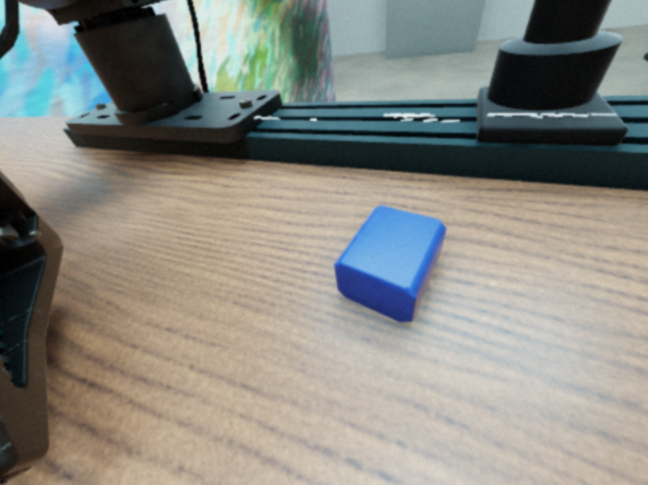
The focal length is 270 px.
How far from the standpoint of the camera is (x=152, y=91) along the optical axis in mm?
176

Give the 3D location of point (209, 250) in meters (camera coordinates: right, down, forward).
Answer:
(-0.055, 0.003, 0.123)

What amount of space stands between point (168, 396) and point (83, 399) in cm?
2.9

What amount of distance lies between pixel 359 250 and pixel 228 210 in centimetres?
8.7

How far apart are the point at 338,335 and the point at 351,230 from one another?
49 mm

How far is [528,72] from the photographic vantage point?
12.2cm

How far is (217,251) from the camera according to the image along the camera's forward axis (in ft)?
0.40

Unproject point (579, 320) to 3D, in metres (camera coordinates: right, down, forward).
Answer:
(0.072, 0.022, 0.087)

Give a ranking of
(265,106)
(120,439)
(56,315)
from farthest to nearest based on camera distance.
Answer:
1. (265,106)
2. (56,315)
3. (120,439)

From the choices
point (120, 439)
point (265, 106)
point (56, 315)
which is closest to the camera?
point (120, 439)

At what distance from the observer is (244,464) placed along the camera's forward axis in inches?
2.72

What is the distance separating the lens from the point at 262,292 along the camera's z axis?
104mm

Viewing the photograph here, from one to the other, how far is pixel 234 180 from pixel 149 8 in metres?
0.13

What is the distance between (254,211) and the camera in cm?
14.0

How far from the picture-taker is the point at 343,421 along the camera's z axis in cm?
7.4

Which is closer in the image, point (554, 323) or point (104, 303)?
point (554, 323)

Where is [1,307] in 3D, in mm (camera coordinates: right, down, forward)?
(-94, 19, 72)

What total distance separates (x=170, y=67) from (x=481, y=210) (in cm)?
21.7

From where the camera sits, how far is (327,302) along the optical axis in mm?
98

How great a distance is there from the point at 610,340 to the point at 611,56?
0.11 m

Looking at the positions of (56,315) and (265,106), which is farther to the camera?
(265,106)

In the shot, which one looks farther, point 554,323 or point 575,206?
point 575,206

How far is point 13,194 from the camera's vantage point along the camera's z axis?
0.243 ft
